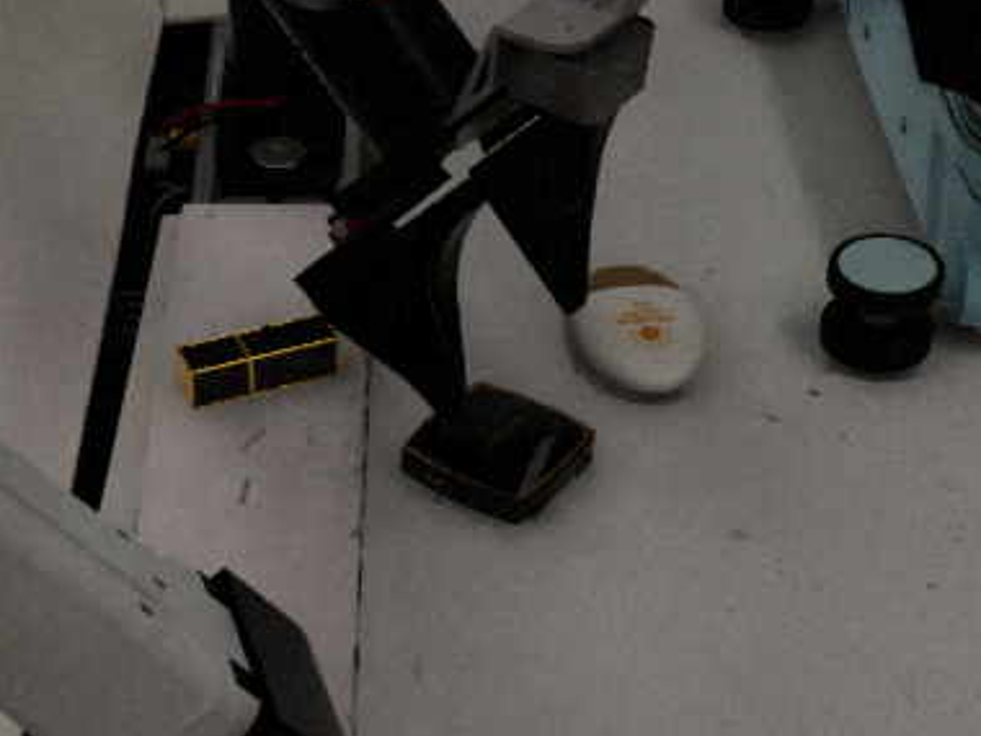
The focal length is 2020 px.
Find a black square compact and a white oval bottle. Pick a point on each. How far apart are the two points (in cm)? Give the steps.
Black square compact: at (499, 458), depth ≈ 89.1 cm
White oval bottle: at (659, 326), depth ≈ 95.6 cm
Offset across the image ≈ 10.4 cm
Depth offset = 95.6 - 89.1 = 6.5 cm
Total distance = √(offset across the image² + depth offset²) = √(10.4² + 6.5²) = 12.3 cm
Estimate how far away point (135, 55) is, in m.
1.196
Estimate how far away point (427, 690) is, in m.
0.813
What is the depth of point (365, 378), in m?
0.964
